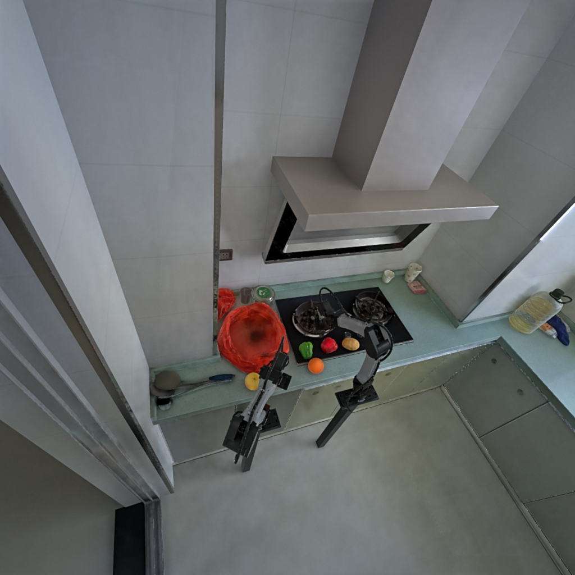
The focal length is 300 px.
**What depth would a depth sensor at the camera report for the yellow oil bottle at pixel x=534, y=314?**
1.88 m.

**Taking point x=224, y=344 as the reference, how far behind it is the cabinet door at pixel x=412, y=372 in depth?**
0.45 m.

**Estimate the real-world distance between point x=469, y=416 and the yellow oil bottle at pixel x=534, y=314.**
0.92 m.

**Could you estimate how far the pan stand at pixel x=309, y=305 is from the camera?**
1.79 m.

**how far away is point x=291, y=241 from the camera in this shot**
1.57 m.

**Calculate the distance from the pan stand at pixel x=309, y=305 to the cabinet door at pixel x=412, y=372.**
0.84 m.

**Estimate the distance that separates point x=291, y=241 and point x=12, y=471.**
2.03 m.

